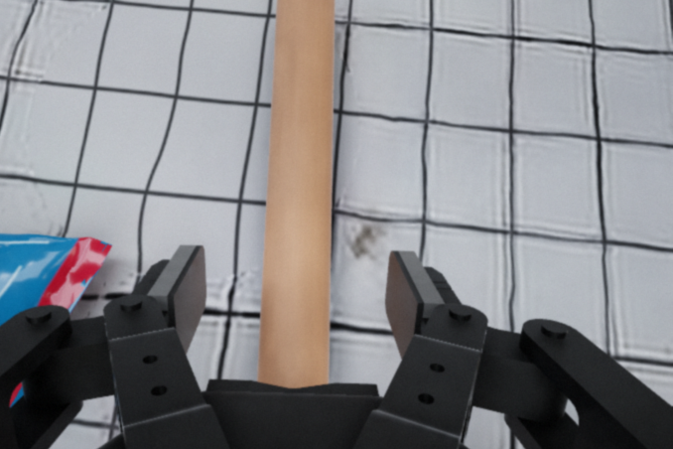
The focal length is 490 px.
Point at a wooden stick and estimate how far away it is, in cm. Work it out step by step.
Location: (286, 273)
Edge pixels: (267, 182), (332, 185)
Size in the image = sqrt((332 - 267)^2 + (185 - 182)^2) = 65 px
Actual size: about 2.6 cm
Depth = focal length * actual size / size in the image = 490 * 2.6 / 65 = 19.6 cm
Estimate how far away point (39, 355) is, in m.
0.10
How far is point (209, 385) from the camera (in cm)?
9.0
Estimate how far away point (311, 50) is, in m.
0.20
